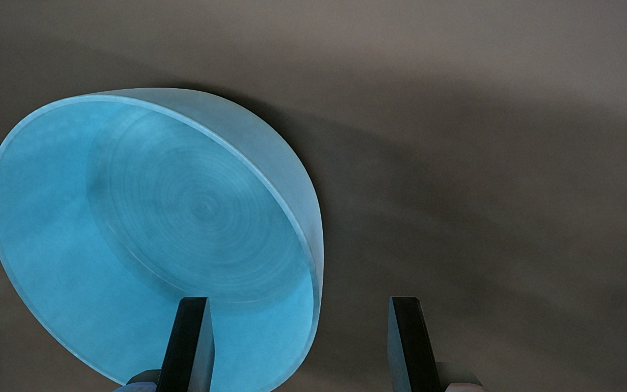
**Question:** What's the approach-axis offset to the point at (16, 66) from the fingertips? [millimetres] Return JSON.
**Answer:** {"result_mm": 101}

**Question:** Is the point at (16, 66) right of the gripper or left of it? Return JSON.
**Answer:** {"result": "left"}

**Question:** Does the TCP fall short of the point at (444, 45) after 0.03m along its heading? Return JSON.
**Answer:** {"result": true}

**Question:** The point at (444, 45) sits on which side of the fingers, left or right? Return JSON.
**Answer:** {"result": "right"}

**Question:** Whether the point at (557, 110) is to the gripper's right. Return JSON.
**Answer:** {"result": true}

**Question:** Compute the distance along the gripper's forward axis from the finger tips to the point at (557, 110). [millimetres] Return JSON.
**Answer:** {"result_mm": 46}

